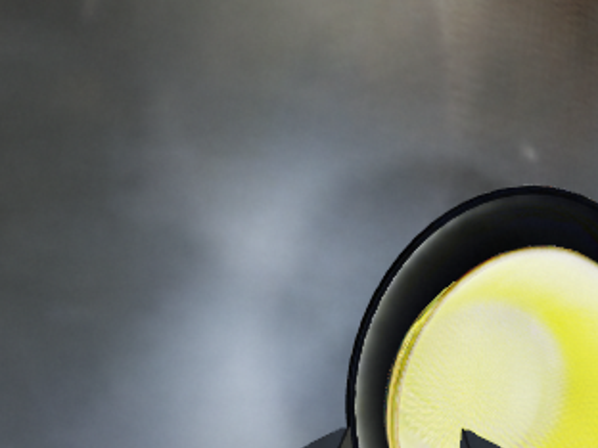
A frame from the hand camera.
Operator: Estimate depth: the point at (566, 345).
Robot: Approx. 0.217m
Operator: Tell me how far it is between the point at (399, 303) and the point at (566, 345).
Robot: Approx. 0.076m
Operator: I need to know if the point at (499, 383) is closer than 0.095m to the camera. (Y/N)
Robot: N
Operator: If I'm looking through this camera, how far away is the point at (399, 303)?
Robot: Approx. 0.211m
